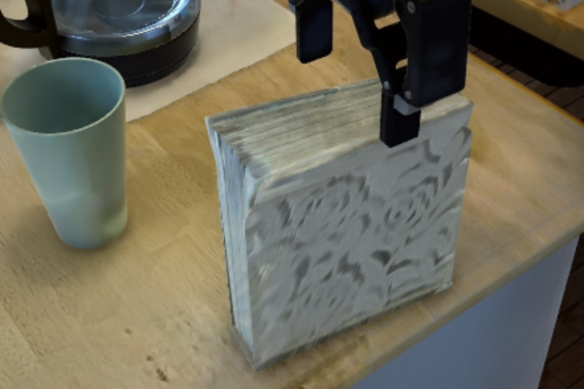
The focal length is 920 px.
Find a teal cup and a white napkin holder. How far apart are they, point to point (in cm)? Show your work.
Teal cup: at (48, 131), depth ≈ 68.6 cm
White napkin holder: at (314, 295), depth ≈ 57.9 cm
Gap in the image plane ≈ 21.5 cm
Depth gap = 68.6 − 57.9 = 10.7 cm
Distance = √(gap in the image plane² + depth gap²) = √(21.5² + 10.7²) = 24.0 cm
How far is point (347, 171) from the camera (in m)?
0.521
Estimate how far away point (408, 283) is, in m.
0.617
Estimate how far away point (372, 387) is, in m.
0.721
